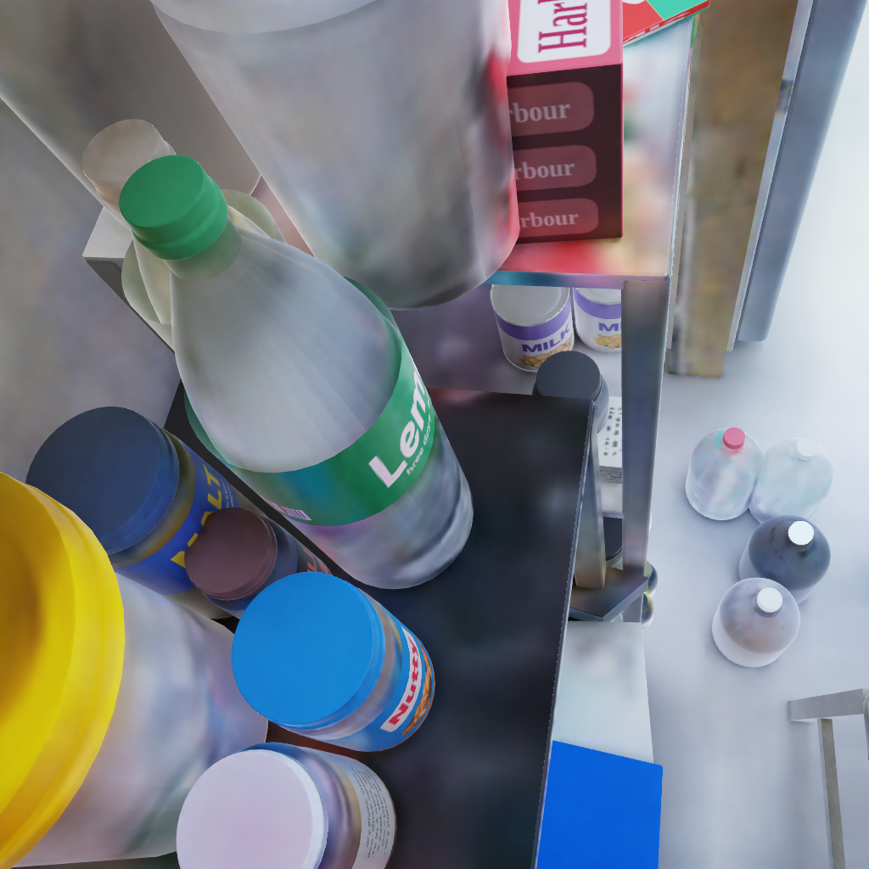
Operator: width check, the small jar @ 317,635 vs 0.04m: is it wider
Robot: yes
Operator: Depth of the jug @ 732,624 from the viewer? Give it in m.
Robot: 1.49
